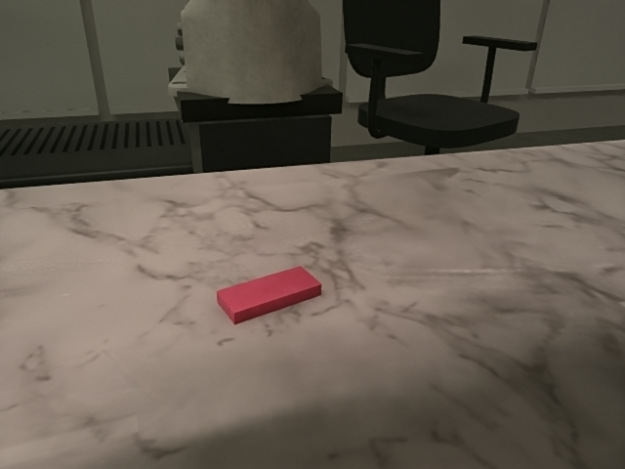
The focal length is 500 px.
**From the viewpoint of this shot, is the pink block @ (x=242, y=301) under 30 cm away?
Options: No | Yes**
Yes

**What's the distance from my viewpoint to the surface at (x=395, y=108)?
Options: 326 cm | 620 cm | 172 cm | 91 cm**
172 cm

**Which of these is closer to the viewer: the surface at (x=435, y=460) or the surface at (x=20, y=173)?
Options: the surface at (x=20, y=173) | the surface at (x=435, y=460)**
the surface at (x=435, y=460)

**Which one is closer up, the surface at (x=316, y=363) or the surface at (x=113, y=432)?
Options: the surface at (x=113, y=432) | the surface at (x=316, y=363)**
the surface at (x=113, y=432)

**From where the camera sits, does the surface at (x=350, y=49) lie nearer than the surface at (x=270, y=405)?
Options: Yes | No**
No

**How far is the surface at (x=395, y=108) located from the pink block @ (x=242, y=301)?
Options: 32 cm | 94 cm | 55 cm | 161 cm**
161 cm

